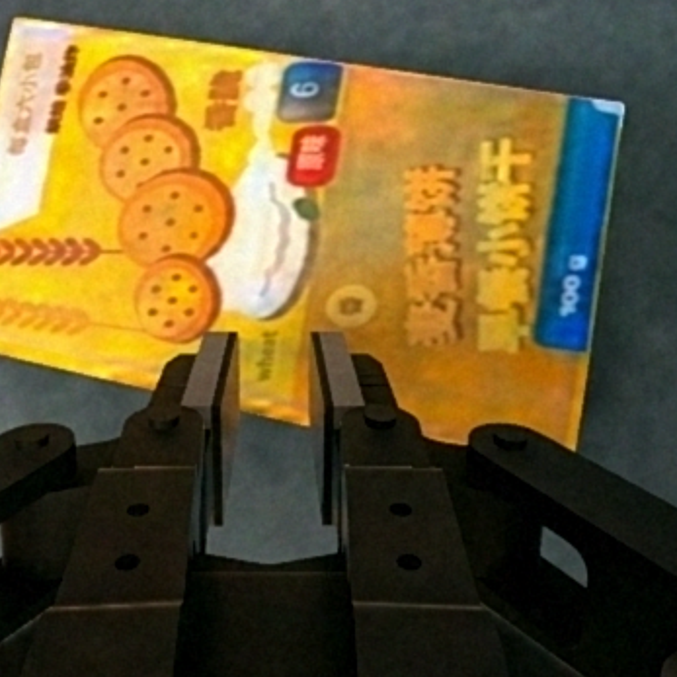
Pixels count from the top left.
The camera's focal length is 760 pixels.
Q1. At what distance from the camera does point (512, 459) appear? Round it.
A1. 4 in

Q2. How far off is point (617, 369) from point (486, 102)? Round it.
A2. 3 in

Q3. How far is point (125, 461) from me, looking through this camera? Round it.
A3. 4 in

